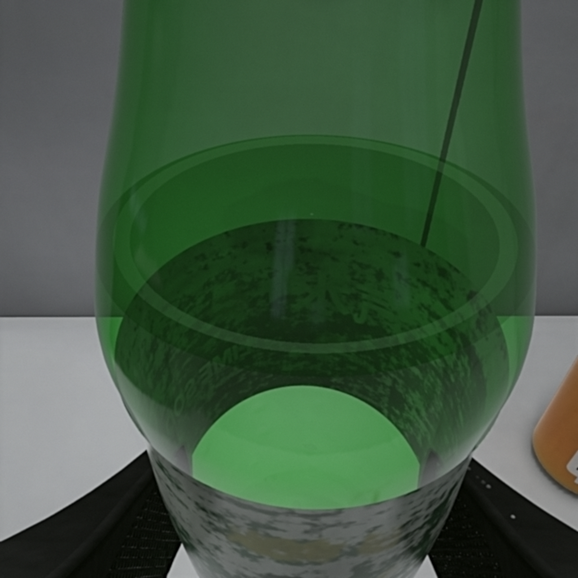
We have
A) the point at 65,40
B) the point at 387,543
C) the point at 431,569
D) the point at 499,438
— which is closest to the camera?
the point at 387,543

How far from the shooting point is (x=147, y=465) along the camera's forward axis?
0.310ft

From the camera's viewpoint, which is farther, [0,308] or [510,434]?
[0,308]

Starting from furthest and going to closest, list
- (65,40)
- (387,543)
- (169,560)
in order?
(65,40), (169,560), (387,543)

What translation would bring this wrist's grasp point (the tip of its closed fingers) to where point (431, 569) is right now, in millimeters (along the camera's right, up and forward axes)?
(64, -87, 91)

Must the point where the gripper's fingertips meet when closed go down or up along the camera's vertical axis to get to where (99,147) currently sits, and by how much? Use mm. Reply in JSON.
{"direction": "up", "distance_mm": 134}

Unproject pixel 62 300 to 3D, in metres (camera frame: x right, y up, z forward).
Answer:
(-0.181, -0.009, 0.346)

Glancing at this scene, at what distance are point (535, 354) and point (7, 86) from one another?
1.248 feet

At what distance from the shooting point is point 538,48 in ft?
0.761

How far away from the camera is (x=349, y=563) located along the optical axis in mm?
61

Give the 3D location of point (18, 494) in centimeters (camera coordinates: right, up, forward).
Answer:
(-14.9, -11.3, 23.9)

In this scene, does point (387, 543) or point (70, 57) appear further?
point (70, 57)

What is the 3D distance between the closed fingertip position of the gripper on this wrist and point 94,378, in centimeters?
23.1

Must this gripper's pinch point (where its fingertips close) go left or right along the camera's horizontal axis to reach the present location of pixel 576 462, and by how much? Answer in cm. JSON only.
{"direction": "right", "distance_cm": 14.1}

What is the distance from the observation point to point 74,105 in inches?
9.94

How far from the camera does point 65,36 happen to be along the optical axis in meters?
0.231

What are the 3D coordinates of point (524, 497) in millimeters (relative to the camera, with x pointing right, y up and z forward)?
(44, -39, 82)

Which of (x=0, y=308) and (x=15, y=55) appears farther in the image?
(x=0, y=308)

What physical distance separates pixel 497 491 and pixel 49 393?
0.955 ft

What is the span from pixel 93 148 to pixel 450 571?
0.277 meters

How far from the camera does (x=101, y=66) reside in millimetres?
239

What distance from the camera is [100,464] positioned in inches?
9.90

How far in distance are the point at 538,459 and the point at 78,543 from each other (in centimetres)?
26.1

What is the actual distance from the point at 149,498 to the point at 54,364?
0.263 meters

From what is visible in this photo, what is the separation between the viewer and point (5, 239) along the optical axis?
12.23 inches

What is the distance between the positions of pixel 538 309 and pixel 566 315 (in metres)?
0.025

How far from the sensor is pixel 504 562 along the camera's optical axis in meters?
0.070
